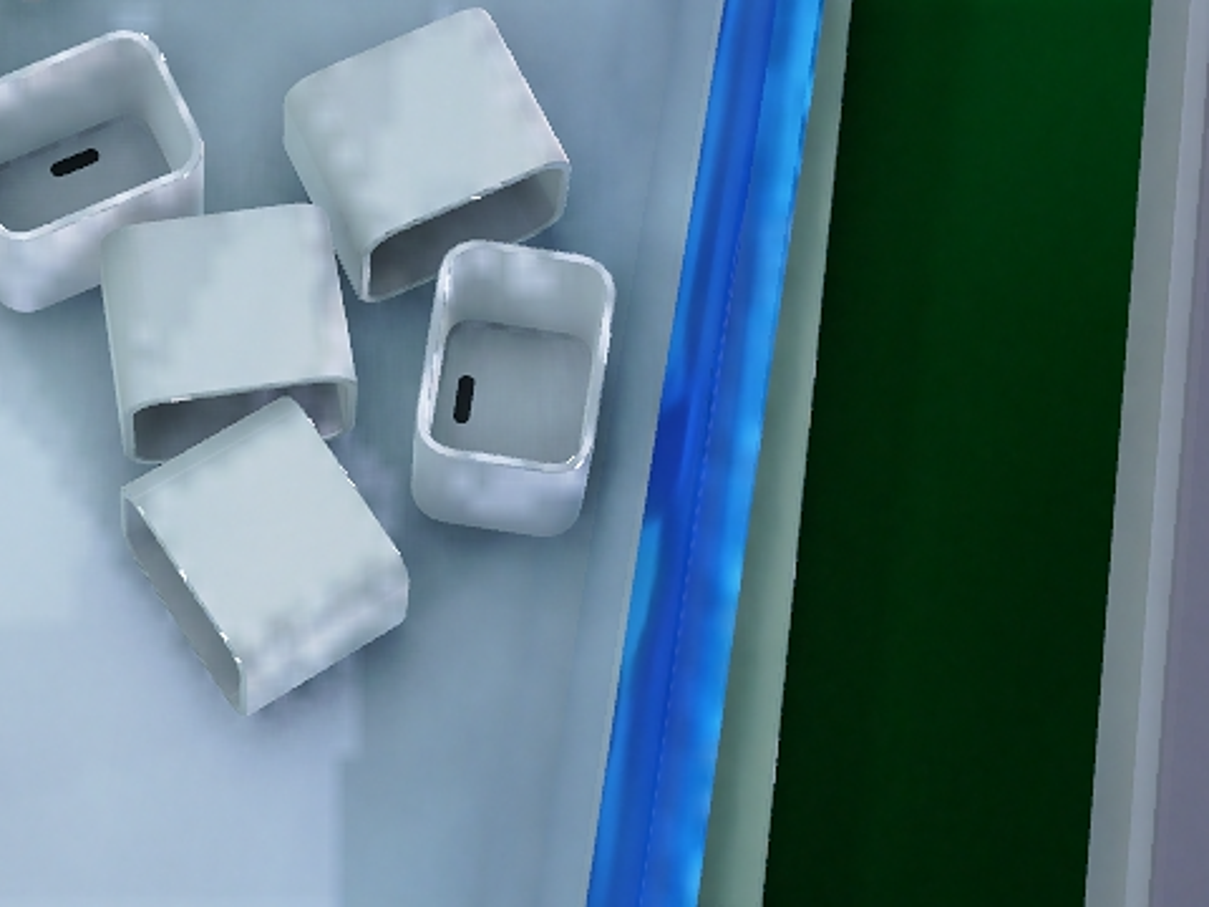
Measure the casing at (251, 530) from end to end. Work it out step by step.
True size ≈ 4.2 cm
Endpoints: (198, 443), (332, 662)
Apparent size = √((332 − 198)² + (662 − 443)²) = 257 px
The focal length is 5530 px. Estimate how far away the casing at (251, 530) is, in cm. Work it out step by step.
Distance = focal length × true size ÷ apparent size = 5530 × 4.2 ÷ 257 = 90.4 cm
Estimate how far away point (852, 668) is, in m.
0.930
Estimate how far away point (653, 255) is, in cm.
93.3
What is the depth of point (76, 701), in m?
0.911
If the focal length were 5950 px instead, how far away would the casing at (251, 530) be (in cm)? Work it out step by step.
Distance = focal length × true size ÷ apparent size = 5950 × 4.2 ÷ 257 = 97.2 cm
